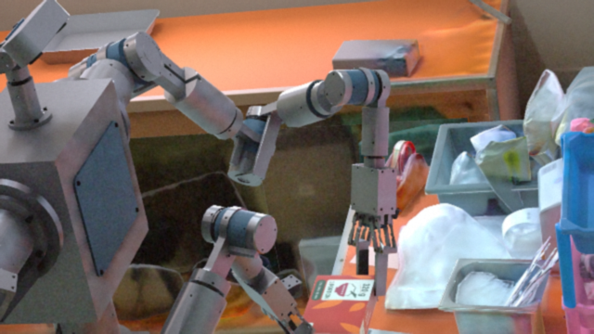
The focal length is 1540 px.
From the camera's point of view, which is nearer: the spot at pixel x=47, y=0 or the spot at pixel x=340, y=282?
a: the spot at pixel x=47, y=0 b: the spot at pixel x=340, y=282
a: the spot at pixel x=47, y=0
How far is the spot at pixel x=294, y=285 from me, looking through this camera?
a: 2.5m b: 1.2m
a: 2.5m
what depth is the spot at pixel x=263, y=284 at
a: 4.2m b: 2.4m c: 12.2m d: 7.1m
b: 2.4m
From the camera, how far is the spot at pixel x=59, y=46?
a: 0.6m b: 2.3m c: 4.3m d: 1.2m
c: 4.3m
